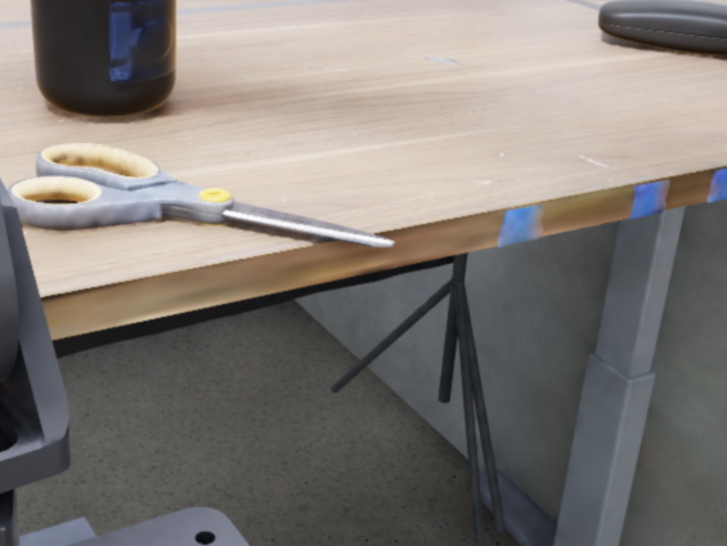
the scissors seen at column 210, row 206 distance from viewpoint (centimetres) = 56.3
the surface at column 462, row 39 distance from viewpoint (centimetres) = 95.4
the surface at column 185, row 410 vs the surface at column 463, row 210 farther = surface at column 185, row 410
more remote of the surface at column 254, row 344 and the surface at column 696, row 336 = surface at column 254, row 344
3D dist the scissors seen at column 210, row 206 to the surface at column 409, row 196 (centimetres) = 12.1
3D distance between the surface at column 254, row 344 and the surface at column 185, row 410 (centimetres) = 26.5
